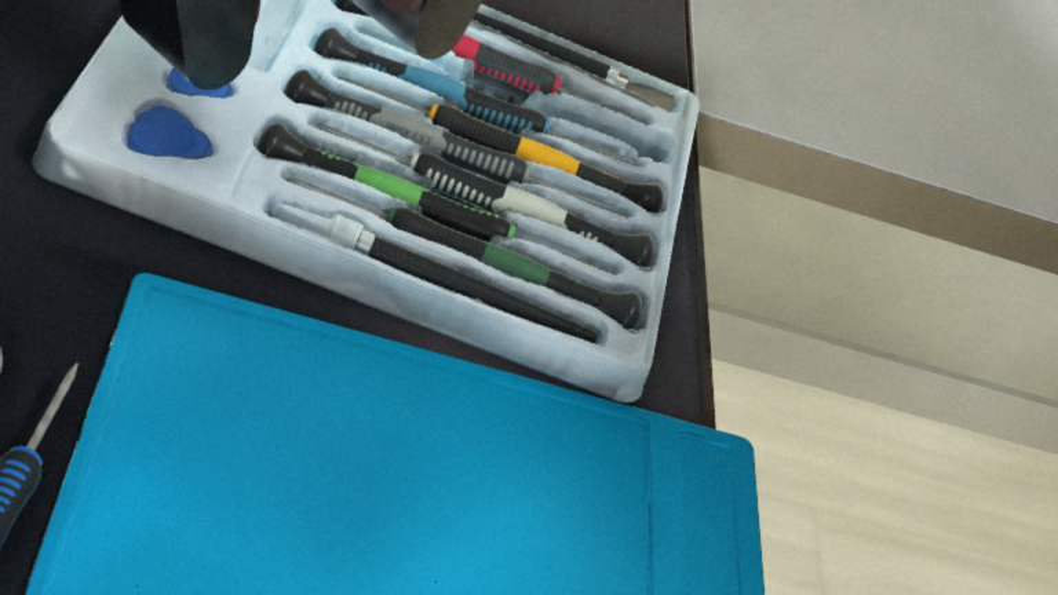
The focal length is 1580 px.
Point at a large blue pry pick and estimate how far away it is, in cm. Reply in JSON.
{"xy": [166, 124], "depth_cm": 56.8}
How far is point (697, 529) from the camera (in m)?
0.54
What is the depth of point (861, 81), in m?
0.80
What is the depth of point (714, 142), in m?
0.74
